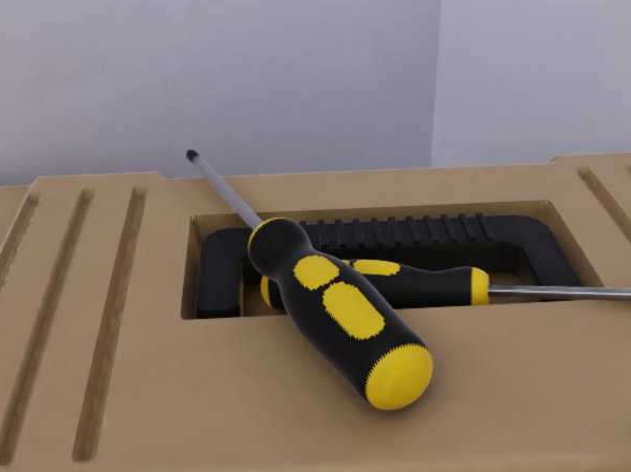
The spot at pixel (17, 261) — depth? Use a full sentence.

In this image, the depth of the spot at pixel (17, 261) is roughly 36cm.

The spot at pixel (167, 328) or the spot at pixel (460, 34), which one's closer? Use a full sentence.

Depth-wise, of the spot at pixel (460, 34) and the spot at pixel (167, 328), the nearer is the spot at pixel (167, 328).

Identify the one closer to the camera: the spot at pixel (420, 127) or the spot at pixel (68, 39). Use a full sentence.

Comparing how far the spot at pixel (420, 127) and the spot at pixel (68, 39) are from the camera, the nearer is the spot at pixel (68, 39).

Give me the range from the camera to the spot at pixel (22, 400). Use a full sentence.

By my estimate, the spot at pixel (22, 400) is 29cm from the camera.

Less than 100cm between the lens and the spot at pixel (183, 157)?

yes

